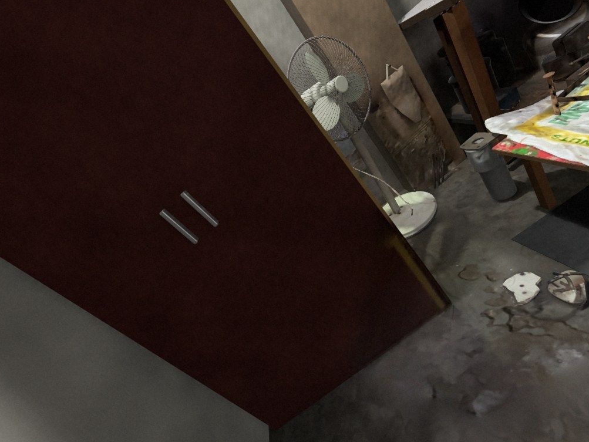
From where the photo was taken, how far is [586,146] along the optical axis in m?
0.78

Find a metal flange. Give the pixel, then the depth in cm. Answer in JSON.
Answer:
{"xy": [491, 136], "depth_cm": 112.8}

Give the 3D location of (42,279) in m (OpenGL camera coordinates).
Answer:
(-0.726, -0.169, -0.802)

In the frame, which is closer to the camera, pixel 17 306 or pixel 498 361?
pixel 17 306

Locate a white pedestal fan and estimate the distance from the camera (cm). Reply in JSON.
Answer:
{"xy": [407, 223], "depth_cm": 153.4}

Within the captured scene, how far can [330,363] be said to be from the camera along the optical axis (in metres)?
1.09

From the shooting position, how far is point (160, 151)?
28.53 inches

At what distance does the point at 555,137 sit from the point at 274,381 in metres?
1.29

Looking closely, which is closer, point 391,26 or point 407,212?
point 391,26

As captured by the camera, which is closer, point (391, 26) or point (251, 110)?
point (251, 110)

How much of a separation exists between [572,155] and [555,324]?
19.79 inches

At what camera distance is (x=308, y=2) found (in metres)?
1.27

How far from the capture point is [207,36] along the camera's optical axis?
2.129 feet

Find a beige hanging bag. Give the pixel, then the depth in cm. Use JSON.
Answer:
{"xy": [400, 81], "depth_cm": 140.8}

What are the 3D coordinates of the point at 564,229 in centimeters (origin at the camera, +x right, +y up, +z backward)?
(98.5, -3.2, -100.4)

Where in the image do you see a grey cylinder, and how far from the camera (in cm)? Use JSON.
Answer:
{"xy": [505, 184], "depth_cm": 123.2}

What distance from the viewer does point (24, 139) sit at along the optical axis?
67.1 cm

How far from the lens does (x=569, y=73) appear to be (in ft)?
3.82

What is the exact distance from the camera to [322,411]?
111.6 cm

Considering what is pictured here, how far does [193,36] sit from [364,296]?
0.93 m

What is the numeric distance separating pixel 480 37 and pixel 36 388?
7.385ft
